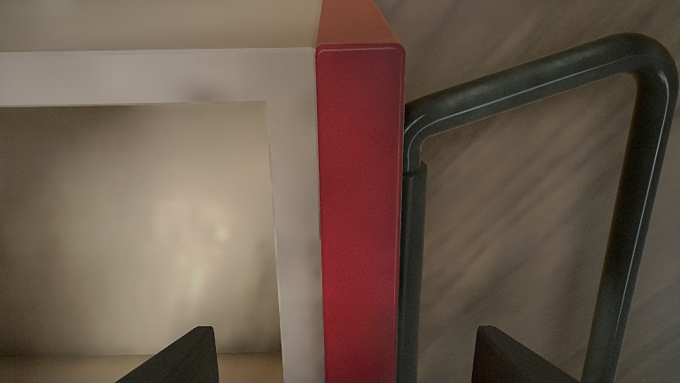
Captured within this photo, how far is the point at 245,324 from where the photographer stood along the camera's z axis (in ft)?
0.582

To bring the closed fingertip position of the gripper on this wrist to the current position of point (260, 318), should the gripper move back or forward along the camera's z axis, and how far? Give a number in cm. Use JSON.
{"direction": "forward", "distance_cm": 7.0}

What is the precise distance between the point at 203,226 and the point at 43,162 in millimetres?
45

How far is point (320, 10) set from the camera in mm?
91

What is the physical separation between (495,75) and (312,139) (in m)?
0.058

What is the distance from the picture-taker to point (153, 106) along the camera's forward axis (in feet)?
0.492

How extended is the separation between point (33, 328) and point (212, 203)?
0.071 metres

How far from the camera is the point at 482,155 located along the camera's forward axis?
0.154m

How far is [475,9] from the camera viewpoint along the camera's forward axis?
13.9 centimetres

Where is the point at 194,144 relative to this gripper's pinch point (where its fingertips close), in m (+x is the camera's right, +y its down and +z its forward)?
(-0.039, -0.042, 0.048)

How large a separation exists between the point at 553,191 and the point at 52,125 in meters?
0.133

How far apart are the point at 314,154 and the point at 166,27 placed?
1.11 inches

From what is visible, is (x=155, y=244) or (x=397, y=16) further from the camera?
(x=155, y=244)

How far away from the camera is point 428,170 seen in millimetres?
157

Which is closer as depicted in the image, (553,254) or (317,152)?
(317,152)

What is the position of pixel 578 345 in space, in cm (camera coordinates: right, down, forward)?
(7.1, 4.6, 17.4)

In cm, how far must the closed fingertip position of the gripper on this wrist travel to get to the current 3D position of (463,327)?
8.0

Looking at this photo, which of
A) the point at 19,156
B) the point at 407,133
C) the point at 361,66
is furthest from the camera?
the point at 19,156

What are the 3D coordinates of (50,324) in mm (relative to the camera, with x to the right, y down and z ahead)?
(-88, 40, 176)

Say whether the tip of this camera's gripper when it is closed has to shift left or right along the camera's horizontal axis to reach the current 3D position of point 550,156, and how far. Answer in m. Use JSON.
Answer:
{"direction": "right", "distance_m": 0.054}

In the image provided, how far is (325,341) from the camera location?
74mm

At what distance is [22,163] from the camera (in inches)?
6.12

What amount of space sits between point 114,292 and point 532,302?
12.3cm

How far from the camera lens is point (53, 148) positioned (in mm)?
154

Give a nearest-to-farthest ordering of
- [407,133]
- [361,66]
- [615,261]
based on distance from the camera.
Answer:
1. [361,66]
2. [407,133]
3. [615,261]

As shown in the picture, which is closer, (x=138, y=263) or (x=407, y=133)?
(x=407, y=133)

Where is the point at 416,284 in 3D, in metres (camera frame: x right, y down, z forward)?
(0.016, 0.019, 0.119)
